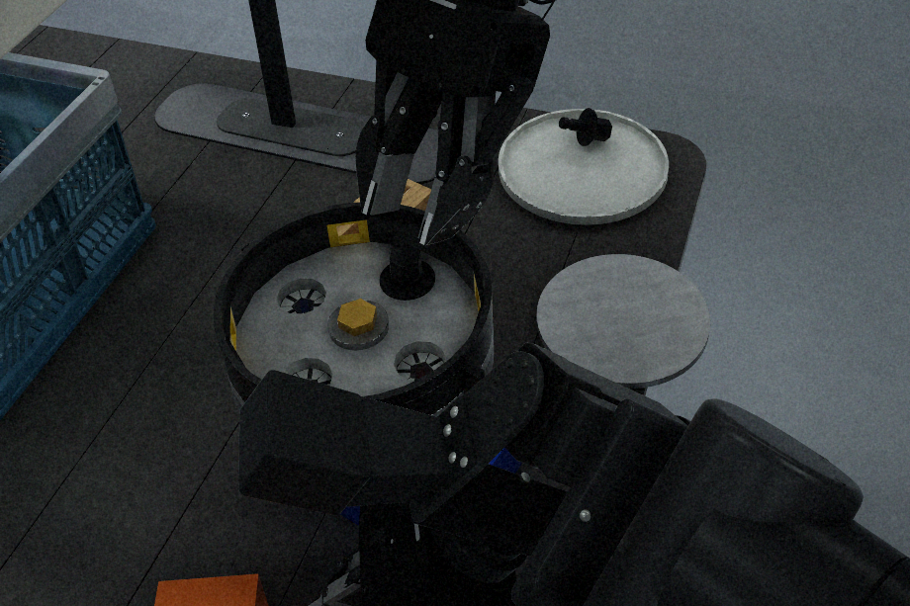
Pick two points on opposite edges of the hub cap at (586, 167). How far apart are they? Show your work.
True size ≈ 14.2 cm
Edges: (498, 167), (668, 167)
Size in the image = 668 − 498 = 170 px
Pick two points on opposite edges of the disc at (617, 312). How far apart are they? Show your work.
True size ≈ 12.4 cm
Edges: (550, 281), (703, 352)
Size in the image = √((703 − 550)² + (352 − 281)²) = 169 px
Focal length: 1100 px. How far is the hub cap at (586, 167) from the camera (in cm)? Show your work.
Distance = focal length × true size / size in the image = 1100 × 14.2 / 170 = 91.9 cm
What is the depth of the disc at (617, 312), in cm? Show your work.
Distance = focal length × true size / size in the image = 1100 × 12.4 / 169 = 80.7 cm
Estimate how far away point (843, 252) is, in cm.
180.6
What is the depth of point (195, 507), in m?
0.680
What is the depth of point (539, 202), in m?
0.885
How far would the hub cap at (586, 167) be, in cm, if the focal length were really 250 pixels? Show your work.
Distance = focal length × true size / size in the image = 250 × 14.2 / 170 = 20.9 cm
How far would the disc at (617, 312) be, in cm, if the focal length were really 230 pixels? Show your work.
Distance = focal length × true size / size in the image = 230 × 12.4 / 169 = 16.9 cm
